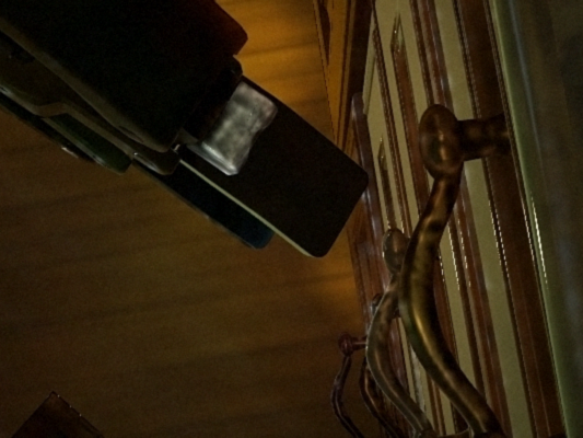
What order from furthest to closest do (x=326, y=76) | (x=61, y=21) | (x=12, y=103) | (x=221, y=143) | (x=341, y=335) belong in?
1. (x=326, y=76)
2. (x=341, y=335)
3. (x=12, y=103)
4. (x=221, y=143)
5. (x=61, y=21)

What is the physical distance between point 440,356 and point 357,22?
400mm

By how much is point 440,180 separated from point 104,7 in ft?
0.355

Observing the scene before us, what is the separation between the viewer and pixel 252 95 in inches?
8.73

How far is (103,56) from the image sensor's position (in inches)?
7.55

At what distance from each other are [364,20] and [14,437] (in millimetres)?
500

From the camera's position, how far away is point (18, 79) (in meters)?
0.219

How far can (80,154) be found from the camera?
0.285m

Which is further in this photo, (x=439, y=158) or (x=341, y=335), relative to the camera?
(x=341, y=335)

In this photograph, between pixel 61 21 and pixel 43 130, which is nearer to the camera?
pixel 61 21

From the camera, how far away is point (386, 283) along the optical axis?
0.702m

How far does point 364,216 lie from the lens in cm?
75.9

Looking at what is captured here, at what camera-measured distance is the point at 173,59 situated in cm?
19.9

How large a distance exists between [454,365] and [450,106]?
10.9cm

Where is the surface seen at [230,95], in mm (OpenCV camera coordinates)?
(-12, -24, 222)

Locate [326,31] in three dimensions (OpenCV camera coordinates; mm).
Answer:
(28, -149, 919)

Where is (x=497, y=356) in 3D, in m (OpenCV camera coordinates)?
(0.059, 0.039, 0.332)

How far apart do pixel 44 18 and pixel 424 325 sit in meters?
0.119

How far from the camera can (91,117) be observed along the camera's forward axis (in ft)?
0.723

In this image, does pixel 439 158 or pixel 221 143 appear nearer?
pixel 221 143

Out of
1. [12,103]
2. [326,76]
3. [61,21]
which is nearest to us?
[61,21]

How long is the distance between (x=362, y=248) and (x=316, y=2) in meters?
0.203

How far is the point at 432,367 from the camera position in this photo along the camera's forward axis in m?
0.262
